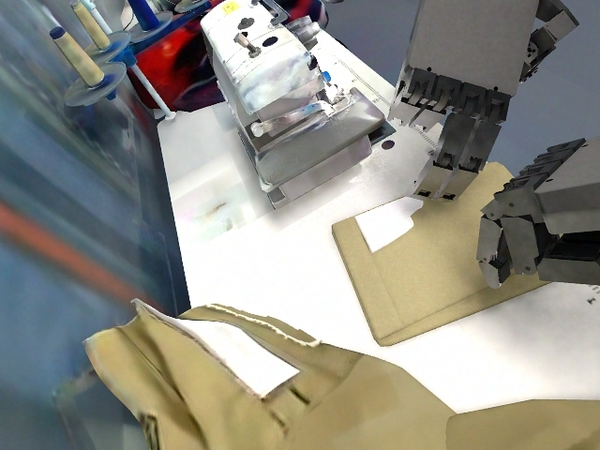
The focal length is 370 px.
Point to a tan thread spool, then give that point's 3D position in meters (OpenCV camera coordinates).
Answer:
(63,38), at (-0.387, -0.304, 0.608)

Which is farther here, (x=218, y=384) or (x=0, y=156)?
(x=0, y=156)

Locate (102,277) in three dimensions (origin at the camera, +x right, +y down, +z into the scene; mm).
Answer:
(-283, 75, 533)

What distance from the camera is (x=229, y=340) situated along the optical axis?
49.1 cm

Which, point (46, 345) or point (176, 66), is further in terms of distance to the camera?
point (176, 66)

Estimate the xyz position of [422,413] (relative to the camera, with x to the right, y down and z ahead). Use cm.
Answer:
(13.0, 20.1, 39.4)

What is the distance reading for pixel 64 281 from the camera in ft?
1.50

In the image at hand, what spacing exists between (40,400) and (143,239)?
39.6cm

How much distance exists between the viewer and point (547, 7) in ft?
1.35

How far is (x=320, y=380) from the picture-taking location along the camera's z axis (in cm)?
43.9

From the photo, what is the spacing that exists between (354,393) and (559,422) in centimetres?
19.4

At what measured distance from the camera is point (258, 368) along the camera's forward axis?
45.7cm

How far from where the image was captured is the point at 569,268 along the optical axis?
27.6cm

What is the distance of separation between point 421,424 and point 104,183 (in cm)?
64.0

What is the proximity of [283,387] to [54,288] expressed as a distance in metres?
0.29

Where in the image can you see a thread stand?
(87, 95)

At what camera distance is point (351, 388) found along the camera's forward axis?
1.371 feet

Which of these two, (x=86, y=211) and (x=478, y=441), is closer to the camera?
(x=478, y=441)

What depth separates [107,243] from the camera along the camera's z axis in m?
0.59
